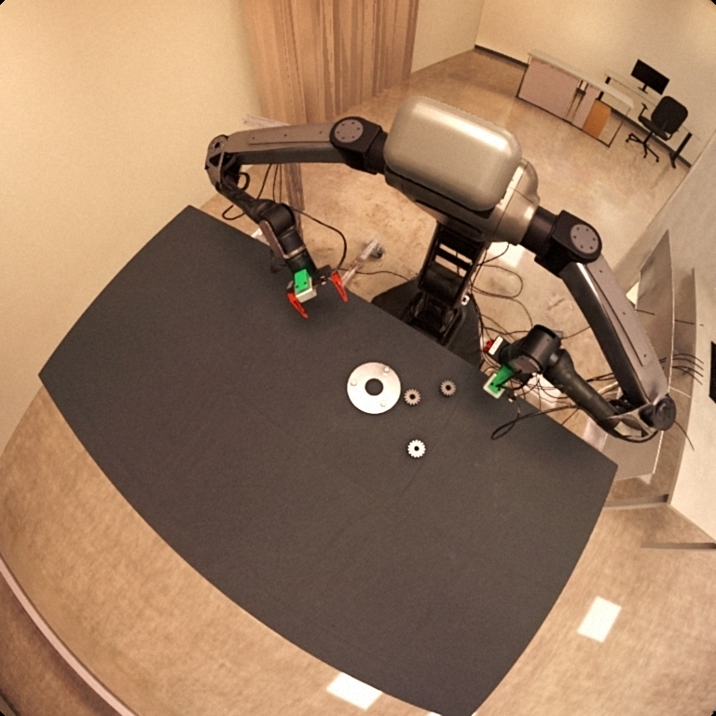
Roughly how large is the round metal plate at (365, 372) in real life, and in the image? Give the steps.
Actual size ≈ 13.6 cm
Edges: (347, 387), (399, 387)
Size in the image = 399 − 347 = 52 px
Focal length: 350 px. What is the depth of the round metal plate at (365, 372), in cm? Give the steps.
Distance = focal length × actual size / size in the image = 350 × 13.6 / 52 = 91.5 cm
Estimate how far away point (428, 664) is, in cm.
62.1
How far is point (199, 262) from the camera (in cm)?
106.3
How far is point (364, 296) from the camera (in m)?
2.07
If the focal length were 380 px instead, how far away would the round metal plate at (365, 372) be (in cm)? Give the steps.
Distance = focal length × actual size / size in the image = 380 × 13.6 / 52 = 99.4 cm
